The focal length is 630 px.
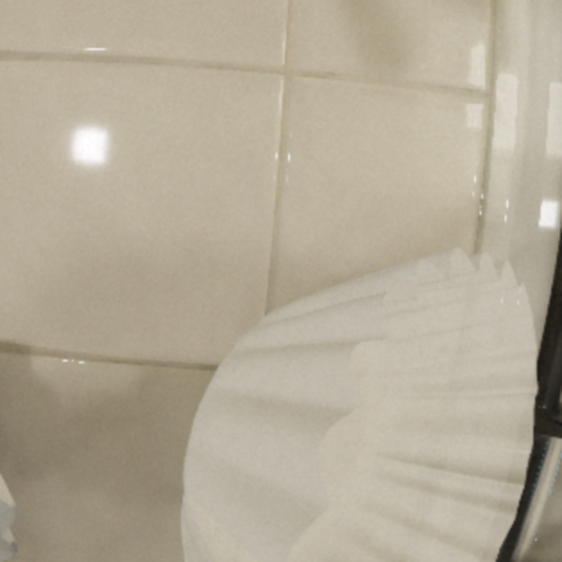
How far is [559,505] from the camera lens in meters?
0.310

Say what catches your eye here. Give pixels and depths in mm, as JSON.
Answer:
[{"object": "liner", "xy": [285, 391], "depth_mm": 133}]

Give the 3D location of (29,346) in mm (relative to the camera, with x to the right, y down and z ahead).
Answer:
(-95, 27, 227)

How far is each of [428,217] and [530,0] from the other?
0.100 meters

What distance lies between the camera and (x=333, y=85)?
217 mm

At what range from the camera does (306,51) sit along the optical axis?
21.3 centimetres

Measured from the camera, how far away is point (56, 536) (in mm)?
250

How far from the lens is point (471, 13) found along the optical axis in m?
0.218

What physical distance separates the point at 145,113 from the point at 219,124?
0.026 metres

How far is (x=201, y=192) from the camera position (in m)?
0.220

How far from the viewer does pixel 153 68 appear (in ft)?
0.679

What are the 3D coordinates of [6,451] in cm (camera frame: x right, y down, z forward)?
(-11.0, 7.3, 23.7)

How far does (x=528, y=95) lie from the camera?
23.7 cm
